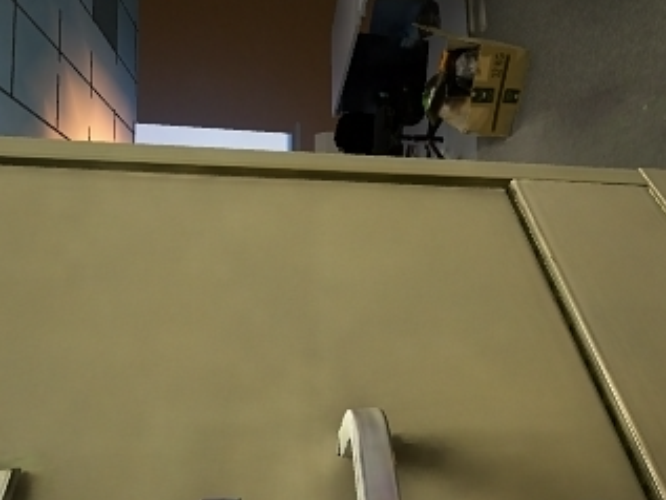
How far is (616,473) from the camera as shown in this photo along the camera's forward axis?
0.145m

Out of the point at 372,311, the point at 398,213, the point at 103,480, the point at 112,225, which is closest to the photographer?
the point at 103,480

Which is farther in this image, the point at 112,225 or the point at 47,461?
the point at 112,225

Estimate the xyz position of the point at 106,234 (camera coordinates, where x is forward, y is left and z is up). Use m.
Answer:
(0.203, 0.086, 0.006)

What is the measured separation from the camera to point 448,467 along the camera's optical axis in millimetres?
145

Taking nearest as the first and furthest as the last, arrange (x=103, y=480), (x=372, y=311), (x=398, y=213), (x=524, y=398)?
(x=103, y=480) < (x=524, y=398) < (x=372, y=311) < (x=398, y=213)

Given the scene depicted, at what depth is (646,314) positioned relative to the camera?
0.614 ft

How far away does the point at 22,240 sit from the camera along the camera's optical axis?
197mm

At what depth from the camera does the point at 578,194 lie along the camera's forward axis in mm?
241

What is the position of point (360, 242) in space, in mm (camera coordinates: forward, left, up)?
(211, -13, 3)

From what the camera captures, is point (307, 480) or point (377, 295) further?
point (377, 295)

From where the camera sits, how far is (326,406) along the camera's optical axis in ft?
0.515

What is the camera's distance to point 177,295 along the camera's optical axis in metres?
0.184

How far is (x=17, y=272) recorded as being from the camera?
187 mm

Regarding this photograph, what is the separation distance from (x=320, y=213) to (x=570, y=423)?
0.438ft

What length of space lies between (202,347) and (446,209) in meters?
0.128

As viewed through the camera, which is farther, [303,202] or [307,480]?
[303,202]

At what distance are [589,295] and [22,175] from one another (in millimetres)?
243

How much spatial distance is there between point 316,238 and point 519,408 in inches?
4.20

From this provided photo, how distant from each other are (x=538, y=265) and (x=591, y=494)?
0.100 metres

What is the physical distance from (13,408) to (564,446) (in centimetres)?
17.0

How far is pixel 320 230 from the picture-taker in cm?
21.4

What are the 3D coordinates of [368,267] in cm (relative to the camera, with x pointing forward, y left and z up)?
(20.1, -1.6, -0.8)
